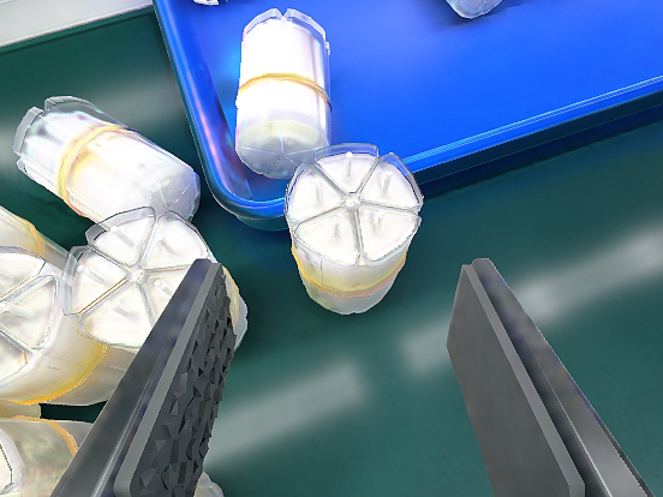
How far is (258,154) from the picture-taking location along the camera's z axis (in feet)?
0.55

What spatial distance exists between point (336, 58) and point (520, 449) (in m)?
0.20

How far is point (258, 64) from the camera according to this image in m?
0.17

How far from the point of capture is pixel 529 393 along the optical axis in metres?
0.06

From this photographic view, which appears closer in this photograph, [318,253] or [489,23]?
[318,253]

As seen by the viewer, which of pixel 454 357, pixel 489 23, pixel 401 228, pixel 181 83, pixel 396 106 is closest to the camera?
pixel 454 357

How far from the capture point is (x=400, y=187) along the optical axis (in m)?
0.12

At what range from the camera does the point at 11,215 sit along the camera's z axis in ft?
0.46

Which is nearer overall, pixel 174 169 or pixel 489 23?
pixel 174 169

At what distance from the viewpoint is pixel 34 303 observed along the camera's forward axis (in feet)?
0.36

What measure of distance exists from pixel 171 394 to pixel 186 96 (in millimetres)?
143

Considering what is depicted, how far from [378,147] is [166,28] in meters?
0.11

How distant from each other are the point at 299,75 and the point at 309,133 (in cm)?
2.5

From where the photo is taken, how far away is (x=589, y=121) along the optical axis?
0.614ft

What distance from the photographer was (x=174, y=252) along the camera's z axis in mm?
115

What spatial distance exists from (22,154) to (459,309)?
0.547 ft

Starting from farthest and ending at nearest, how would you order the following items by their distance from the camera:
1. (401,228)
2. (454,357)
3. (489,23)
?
(489,23) > (401,228) > (454,357)

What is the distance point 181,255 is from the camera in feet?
0.38

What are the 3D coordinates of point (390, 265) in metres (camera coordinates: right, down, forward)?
(0.018, 0.005, 0.126)

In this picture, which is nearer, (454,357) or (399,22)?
(454,357)

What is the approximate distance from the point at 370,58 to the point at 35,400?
0.20m

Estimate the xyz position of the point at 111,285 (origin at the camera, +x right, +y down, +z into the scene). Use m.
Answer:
(-0.060, 0.010, 0.113)

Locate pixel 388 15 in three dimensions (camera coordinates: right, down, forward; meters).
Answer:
(0.031, -0.128, 0.230)
